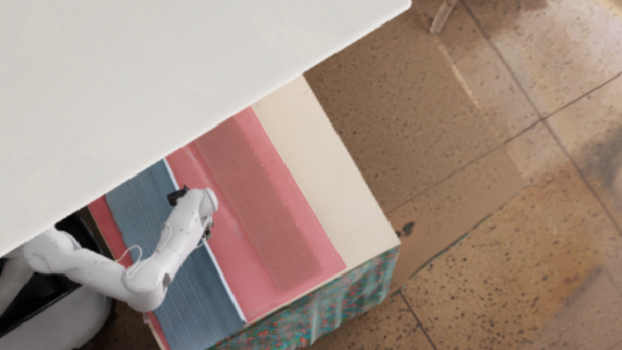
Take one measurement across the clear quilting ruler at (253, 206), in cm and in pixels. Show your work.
Real span ≈ 15.1 cm
Edges: (236, 217), (278, 192)
Apparent span = √((278 - 236)² + (217 - 192)²) = 49 px
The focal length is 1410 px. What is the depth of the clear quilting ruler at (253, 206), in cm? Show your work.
Depth = focal length · real span / apparent span = 1410 · 15.1 / 49 = 434.5 cm
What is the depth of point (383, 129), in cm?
526.0
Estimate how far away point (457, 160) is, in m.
5.227
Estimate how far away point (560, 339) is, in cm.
503.5
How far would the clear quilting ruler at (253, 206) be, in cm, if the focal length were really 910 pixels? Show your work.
Depth = focal length · real span / apparent span = 910 · 15.1 / 49 = 280.4 cm
